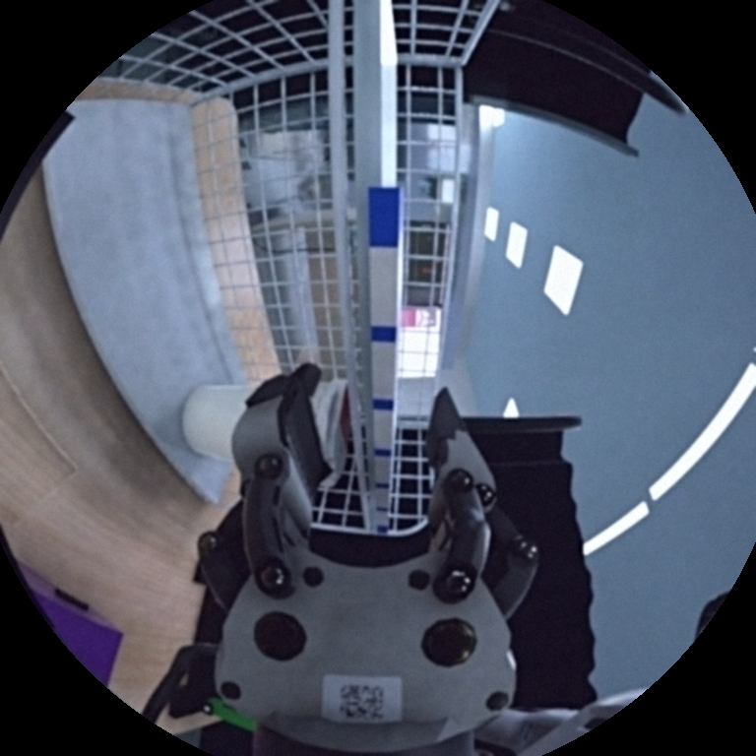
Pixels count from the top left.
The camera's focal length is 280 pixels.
Q: How far laterally do the gripper fingers have to travel to be aligned with point (423, 60) in inches? Count right as positive.
A: 1.3
Q: From fingertips to point (335, 409), what's the distance in inches?
A: 3.8
Q: With 4 inches more along my pointing direction, would I still be short of point (423, 60)? (Y/N)
A: Y
Q: lateral offset of point (149, 308) from the gripper fingers in inches? Use signs: + is right.
A: -7.1
Q: please estimate depth for point (149, 308)
I need it in inches.
A: 6.6
